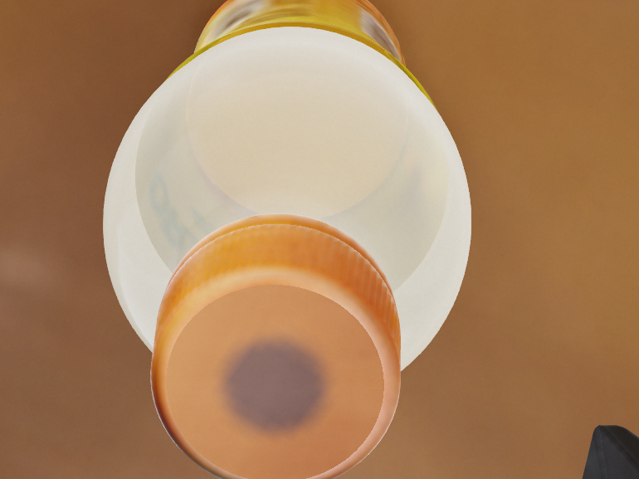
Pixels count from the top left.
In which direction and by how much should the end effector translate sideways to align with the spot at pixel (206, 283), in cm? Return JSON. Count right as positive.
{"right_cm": -0.9}

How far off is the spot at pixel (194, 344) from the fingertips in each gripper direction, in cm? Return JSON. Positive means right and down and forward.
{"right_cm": -1.0, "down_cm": -0.6, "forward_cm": 1.1}

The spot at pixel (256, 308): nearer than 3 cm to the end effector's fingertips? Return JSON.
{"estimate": true}

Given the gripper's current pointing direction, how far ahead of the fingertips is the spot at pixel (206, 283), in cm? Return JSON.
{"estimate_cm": 1.4}

